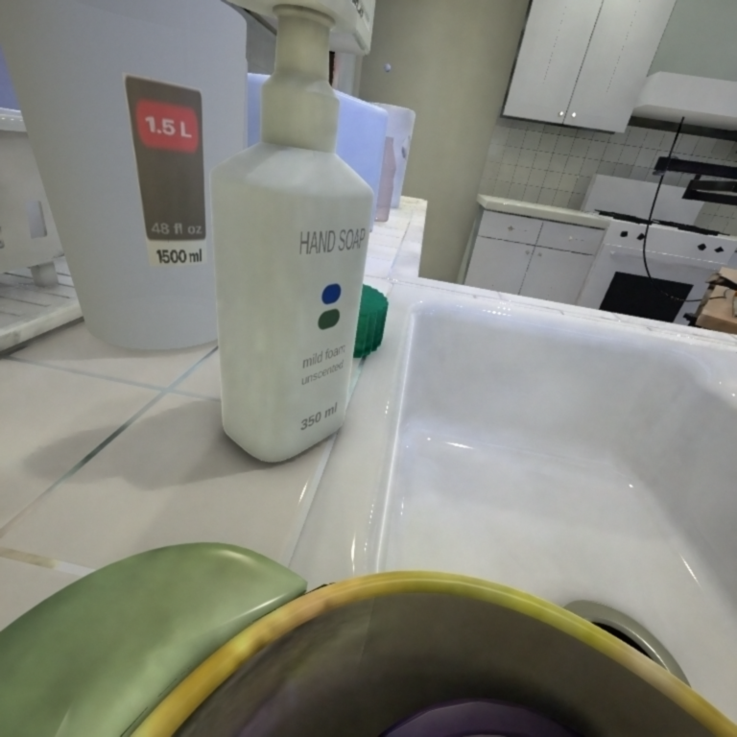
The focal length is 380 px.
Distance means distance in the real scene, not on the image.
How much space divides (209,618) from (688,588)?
0.515 meters

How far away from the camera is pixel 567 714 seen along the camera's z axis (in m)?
0.080

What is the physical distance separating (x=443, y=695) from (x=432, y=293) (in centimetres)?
44.4

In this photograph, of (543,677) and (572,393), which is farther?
(572,393)

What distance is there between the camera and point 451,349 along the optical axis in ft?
1.637

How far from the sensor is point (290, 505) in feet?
0.579

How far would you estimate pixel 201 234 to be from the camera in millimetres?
246

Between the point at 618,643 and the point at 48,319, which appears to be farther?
the point at 48,319

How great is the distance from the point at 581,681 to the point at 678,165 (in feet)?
3.642

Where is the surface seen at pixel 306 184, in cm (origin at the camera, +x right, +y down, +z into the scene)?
(-2.2, -6.6, 13.9)

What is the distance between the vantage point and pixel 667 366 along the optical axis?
1.522 ft

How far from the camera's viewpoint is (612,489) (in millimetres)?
507

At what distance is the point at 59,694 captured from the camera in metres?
0.053

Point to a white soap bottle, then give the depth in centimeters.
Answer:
(285, 274), 14.9 centimeters

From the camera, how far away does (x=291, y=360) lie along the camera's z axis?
6.67 inches

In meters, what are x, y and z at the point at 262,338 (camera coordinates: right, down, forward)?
(-0.044, -0.013, 0.161)

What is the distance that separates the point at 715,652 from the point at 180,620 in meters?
0.486

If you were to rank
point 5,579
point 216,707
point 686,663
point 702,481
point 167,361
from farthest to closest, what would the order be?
point 702,481, point 686,663, point 167,361, point 5,579, point 216,707
